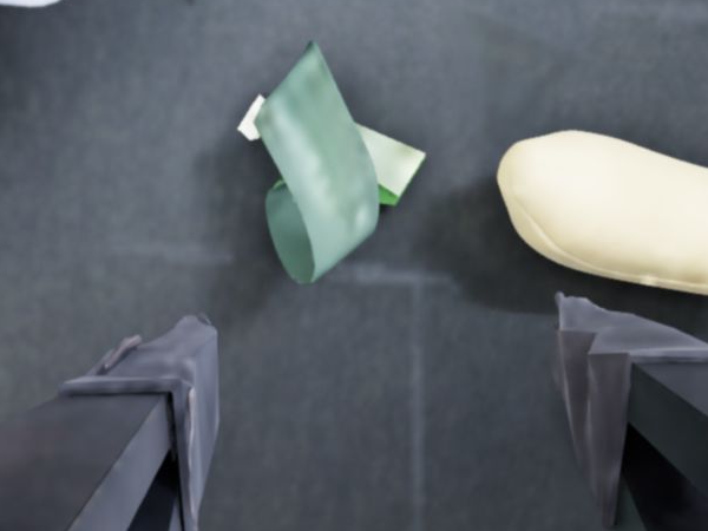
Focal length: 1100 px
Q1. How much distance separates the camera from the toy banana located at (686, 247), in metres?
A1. Approx. 0.259 metres.

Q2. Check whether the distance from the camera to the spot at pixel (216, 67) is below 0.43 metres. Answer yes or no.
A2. Yes.

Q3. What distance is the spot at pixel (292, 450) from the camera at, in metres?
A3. Approx. 0.279 metres.

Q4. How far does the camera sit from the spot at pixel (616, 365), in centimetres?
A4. Approx. 12.2 centimetres.

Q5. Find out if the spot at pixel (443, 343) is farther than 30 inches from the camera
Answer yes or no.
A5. No.

